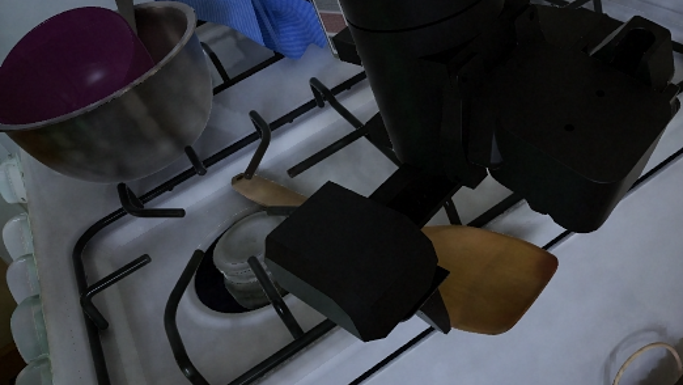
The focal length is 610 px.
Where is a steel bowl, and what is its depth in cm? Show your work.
Location: (128, 138)
Opposite edges: (55, 170), (200, 44)
Apparent size = sqrt((200 - 55)**2 + (170 - 44)**2) = 192 px
Real size ~ 14.5 cm
Distance from the camera = focal length * real size / apparent size = 610 * 14.5 / 192 = 46.1 cm
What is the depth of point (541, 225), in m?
0.378
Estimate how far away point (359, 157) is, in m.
0.503
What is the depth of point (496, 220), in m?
0.381
